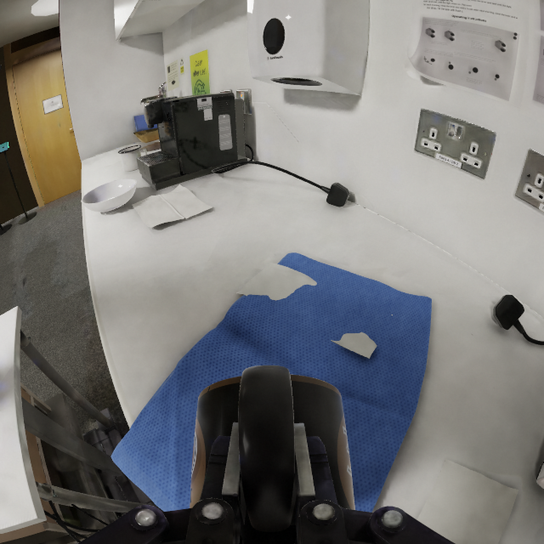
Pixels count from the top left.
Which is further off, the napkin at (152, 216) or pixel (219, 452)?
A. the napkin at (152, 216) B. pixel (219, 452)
A. the napkin at (152, 216)

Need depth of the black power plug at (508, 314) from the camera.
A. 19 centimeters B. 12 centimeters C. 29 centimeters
C. 29 centimeters

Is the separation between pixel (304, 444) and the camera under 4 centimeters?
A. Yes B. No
B. No

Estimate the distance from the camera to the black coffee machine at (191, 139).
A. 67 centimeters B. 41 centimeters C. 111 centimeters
A. 67 centimeters

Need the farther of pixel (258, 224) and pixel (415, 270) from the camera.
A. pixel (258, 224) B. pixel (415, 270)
A. pixel (258, 224)

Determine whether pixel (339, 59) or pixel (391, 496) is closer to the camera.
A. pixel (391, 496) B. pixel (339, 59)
A. pixel (391, 496)

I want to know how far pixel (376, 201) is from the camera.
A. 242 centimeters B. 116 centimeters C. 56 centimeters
C. 56 centimeters

